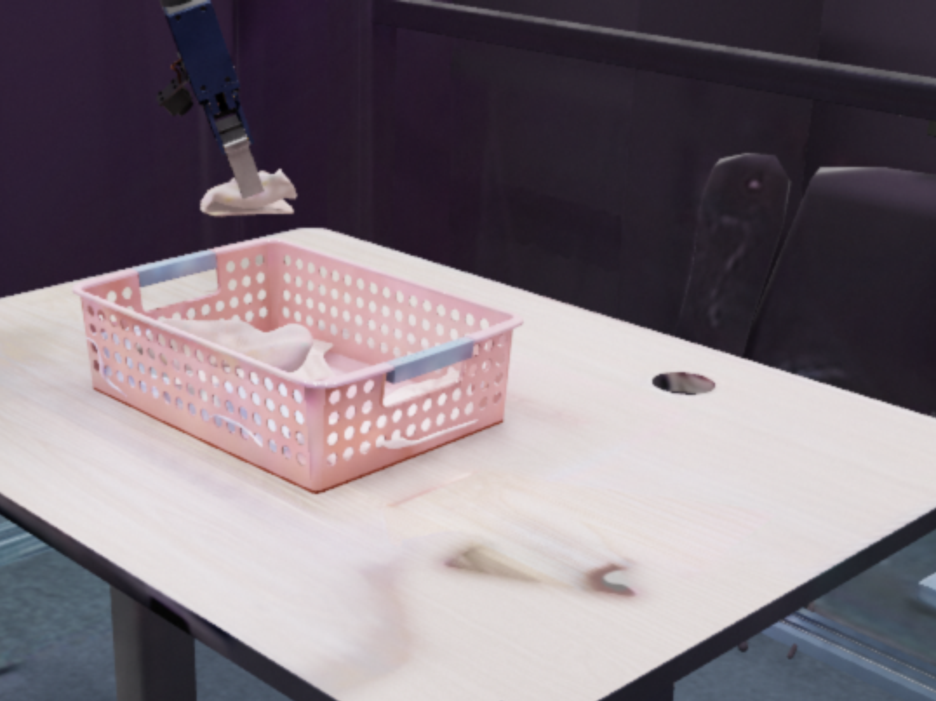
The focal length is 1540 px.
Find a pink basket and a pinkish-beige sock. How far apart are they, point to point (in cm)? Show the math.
Pink basket: pixel (367, 387), depth ≈ 121.4 cm
Pinkish-beige sock: pixel (277, 185), depth ≈ 147.2 cm
Difference across the image ≈ 21.5 cm
Depth difference = 147.2 − 121.4 = 25.8 cm
Straight-line distance = √(difference across the image² + depth difference²) = √(21.5² + 25.8²) = 33.6 cm
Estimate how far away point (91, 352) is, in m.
1.20
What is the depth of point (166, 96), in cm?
139.2
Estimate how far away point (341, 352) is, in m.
1.28
